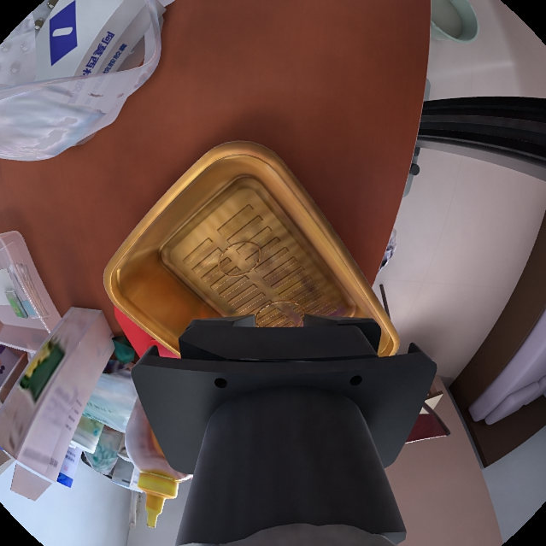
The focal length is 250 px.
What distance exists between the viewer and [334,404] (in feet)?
0.20

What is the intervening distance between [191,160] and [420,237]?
1.17 meters

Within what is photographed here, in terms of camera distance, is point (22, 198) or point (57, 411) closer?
point (57, 411)

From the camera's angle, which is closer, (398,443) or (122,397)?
(398,443)

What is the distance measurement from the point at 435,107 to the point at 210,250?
525mm

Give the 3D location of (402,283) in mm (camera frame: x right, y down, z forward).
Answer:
(669, 53, 1152)

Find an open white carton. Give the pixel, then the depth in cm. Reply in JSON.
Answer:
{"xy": [68, 378], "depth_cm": 14.4}

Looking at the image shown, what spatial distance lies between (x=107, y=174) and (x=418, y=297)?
4.701ft

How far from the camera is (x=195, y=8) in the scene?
8.5cm

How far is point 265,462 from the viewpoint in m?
0.04

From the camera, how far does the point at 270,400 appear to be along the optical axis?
60mm

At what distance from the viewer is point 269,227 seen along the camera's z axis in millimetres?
166

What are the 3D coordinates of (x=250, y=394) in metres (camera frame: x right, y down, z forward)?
(-0.006, 0.035, 0.065)

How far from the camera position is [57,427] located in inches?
4.49

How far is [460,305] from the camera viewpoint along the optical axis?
1.25 m

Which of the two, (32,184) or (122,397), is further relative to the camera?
(122,397)

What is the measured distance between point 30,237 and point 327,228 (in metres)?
0.28

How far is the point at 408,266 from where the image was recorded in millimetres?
1100
